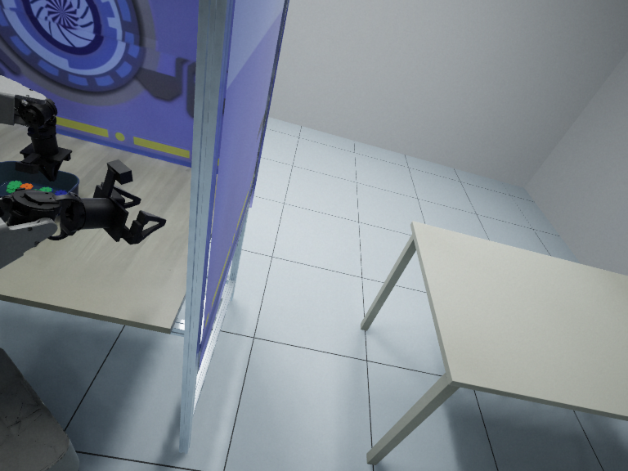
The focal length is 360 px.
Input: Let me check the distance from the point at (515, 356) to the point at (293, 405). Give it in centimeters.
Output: 94 cm
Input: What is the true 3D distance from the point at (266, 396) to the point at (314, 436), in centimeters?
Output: 26 cm
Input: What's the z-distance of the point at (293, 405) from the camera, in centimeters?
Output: 159 cm
